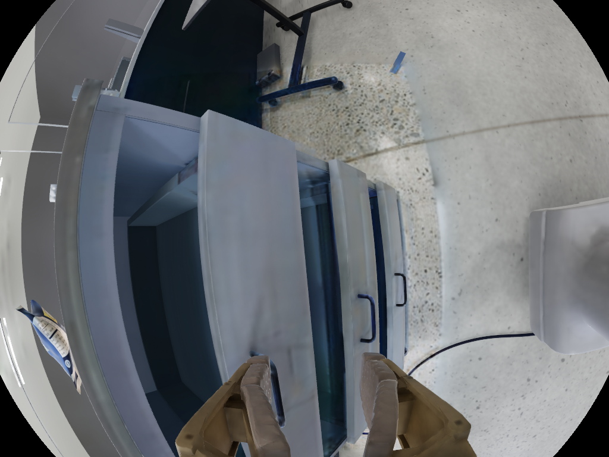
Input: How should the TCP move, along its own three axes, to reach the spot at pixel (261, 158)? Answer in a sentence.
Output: Measured from the fingertips in the gripper frame, the spot at pixel (261, 158) lies 5.6 cm left, 18.1 cm up and 11.6 cm forward.
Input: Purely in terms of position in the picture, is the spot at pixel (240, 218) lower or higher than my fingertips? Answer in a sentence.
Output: In the picture, the spot at pixel (240, 218) appears higher than the fingertips.
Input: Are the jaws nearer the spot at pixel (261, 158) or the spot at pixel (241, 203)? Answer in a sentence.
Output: Of the spot at pixel (261, 158) and the spot at pixel (241, 203), the one closer to the gripper's fingertips is the spot at pixel (241, 203).
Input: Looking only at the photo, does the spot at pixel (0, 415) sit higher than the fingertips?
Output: No.
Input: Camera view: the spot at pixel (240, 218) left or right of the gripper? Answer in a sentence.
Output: To bring the tool in line with the spot at pixel (240, 218), nudge it left.
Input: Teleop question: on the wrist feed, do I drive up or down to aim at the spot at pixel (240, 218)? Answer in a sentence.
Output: The gripper, to aim squarely at the spot at pixel (240, 218), must move in the image up.
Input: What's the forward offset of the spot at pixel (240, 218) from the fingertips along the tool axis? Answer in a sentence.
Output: Only counting the approach direction, the spot at pixel (240, 218) is forward of the fingertip plane by 9.0 cm.
